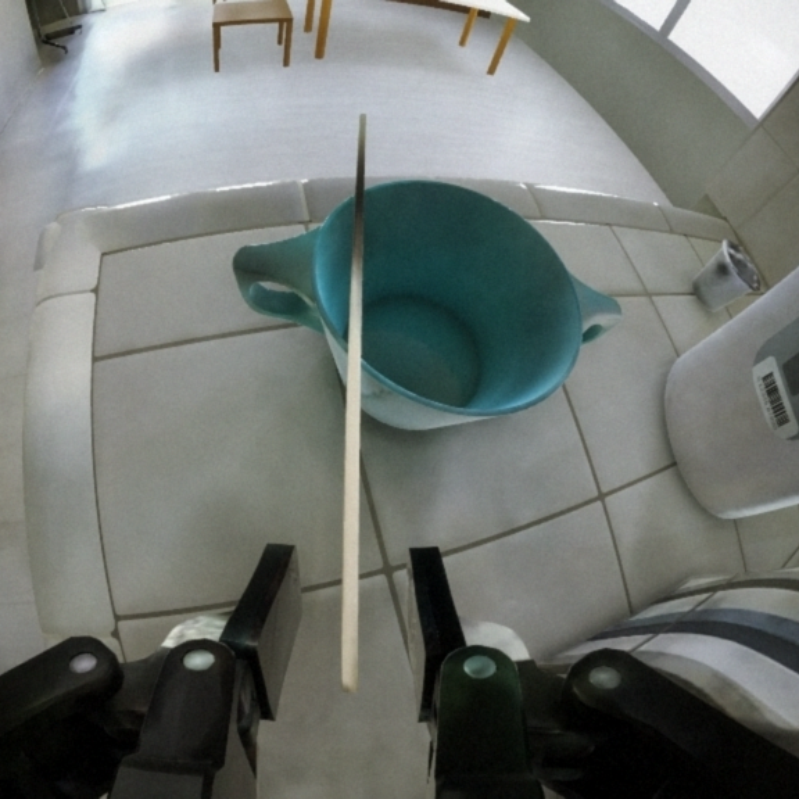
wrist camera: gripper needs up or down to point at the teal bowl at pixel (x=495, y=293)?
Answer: up
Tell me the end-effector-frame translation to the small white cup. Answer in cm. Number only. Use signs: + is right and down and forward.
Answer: 26.0, -10.4, 16.2
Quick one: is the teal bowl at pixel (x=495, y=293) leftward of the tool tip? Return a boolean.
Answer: False
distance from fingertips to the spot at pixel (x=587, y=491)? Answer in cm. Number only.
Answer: 13.7
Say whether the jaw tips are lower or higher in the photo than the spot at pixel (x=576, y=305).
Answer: Lower
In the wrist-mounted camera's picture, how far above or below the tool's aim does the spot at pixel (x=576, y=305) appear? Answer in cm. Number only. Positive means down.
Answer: -6.8
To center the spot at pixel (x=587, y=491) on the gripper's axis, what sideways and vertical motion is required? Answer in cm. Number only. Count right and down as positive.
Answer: 10.8, 1.7
